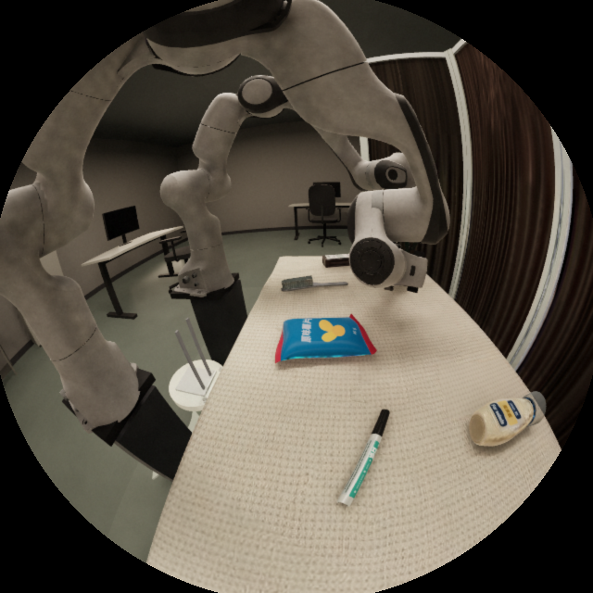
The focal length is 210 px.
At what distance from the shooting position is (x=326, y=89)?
0.446 feet

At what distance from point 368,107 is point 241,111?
42.5 centimetres

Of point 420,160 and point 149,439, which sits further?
point 149,439

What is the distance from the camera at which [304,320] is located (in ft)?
1.40

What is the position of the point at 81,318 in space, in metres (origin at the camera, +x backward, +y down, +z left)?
(-0.187, 0.031, 0.307)

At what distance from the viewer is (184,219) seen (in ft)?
1.73

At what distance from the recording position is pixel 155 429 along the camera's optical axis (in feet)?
0.95

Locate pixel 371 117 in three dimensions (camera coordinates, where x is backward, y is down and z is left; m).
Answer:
(-0.158, -0.192, -0.080)

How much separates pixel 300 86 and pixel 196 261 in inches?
22.34

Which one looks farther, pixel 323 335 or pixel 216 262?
pixel 216 262

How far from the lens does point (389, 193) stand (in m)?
0.30

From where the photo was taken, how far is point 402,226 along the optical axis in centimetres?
29.3

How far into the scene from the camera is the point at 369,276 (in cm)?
30.0

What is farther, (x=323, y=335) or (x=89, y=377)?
(x=323, y=335)

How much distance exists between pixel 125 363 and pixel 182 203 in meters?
0.42

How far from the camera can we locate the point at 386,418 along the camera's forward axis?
241 mm

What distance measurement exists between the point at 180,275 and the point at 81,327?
1.558ft
